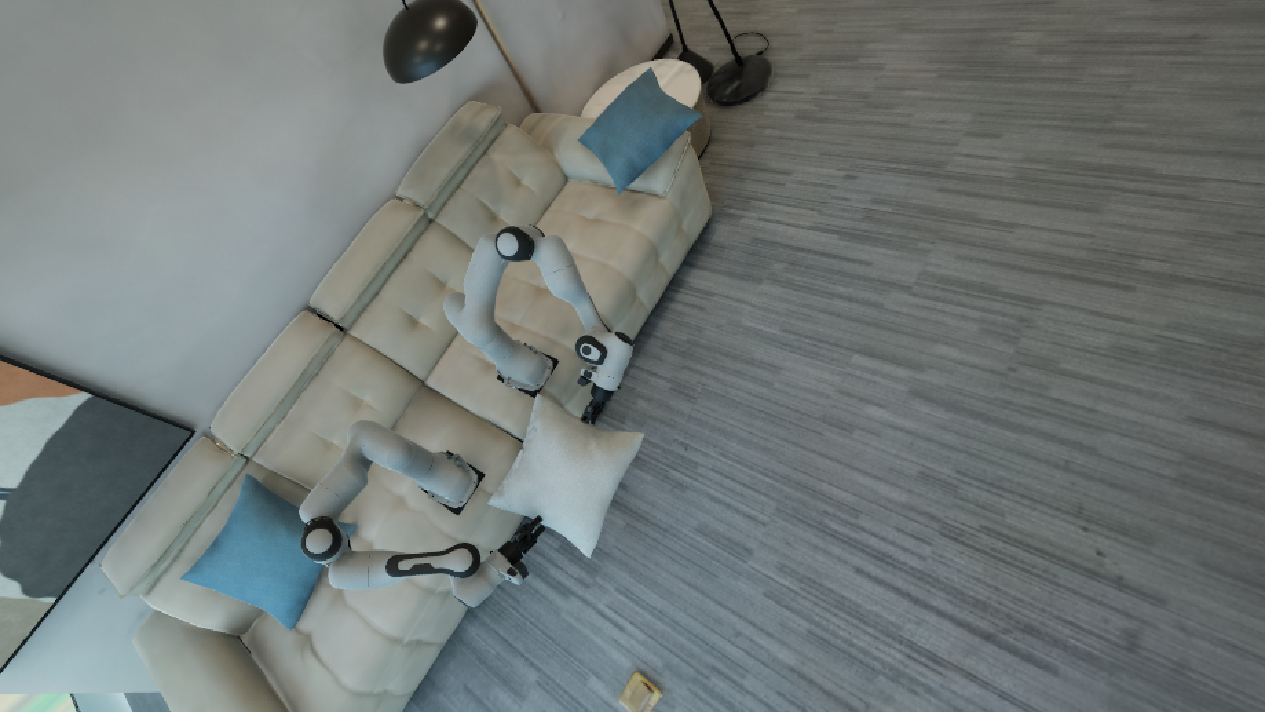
Depth comparison between the blue cushion near [629, 119] and the white cushion near [556, 489]: which is farther?
Answer: The blue cushion
Does the blue cushion near [629, 119] measure less than 30 cm from side to side?
Answer: No
How far off is the black floor lamp near [442, 30] from whoever took this picture? Report lengths in cm. Round it.
Answer: Approximately 184 cm
Estimate, in the real 3D scene, the distance from the black floor lamp near [442, 30] to the white cushion near [556, 489]. Report lengths in cm. Round it.
Answer: Approximately 160 cm
